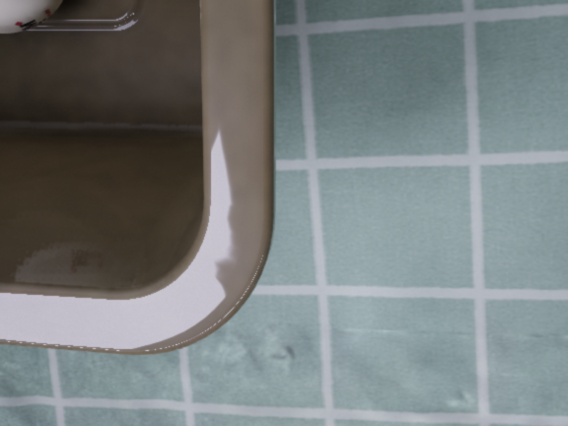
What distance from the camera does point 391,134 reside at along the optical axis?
10.00 inches

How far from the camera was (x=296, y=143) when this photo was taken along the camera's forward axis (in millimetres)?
262

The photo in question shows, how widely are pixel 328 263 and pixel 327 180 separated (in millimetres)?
26

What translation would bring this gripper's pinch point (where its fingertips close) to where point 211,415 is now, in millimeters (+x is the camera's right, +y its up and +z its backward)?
(-22, -44, -185)

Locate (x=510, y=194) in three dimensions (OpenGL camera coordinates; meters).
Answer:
(0.065, 0.005, -0.249)

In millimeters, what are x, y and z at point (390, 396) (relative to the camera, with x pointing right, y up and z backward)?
(33, -57, -270)

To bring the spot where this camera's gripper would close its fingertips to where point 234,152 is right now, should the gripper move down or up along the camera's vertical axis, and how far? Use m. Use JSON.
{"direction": "up", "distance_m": 0.034}

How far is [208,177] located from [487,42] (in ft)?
0.35

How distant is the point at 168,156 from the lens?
0.26 meters

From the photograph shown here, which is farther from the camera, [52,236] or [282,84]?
[282,84]

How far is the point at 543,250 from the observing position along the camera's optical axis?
25.0 centimetres

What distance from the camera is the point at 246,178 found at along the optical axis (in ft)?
0.56

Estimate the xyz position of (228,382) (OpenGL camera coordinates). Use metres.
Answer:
(-0.018, -0.055, -0.285)

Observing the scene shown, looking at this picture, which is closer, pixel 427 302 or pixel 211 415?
pixel 427 302

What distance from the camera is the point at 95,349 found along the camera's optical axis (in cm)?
19.0

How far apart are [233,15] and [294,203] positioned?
10.8 cm

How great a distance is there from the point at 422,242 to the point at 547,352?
0.161ft

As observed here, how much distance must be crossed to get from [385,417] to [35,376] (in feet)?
0.40

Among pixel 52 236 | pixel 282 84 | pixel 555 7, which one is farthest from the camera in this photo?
pixel 282 84

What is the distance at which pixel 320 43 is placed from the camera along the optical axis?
0.832 feet

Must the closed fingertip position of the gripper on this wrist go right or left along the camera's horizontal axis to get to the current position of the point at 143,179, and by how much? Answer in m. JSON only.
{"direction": "left", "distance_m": 0.036}

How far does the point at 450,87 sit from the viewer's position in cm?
24.6

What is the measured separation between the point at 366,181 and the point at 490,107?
0.04m

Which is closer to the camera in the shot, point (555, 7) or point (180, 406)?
point (555, 7)

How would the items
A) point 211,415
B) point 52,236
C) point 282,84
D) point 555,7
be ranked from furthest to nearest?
point 211,415 → point 282,84 → point 555,7 → point 52,236

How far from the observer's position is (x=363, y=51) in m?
0.25

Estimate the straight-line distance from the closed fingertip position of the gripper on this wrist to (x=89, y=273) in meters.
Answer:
0.10
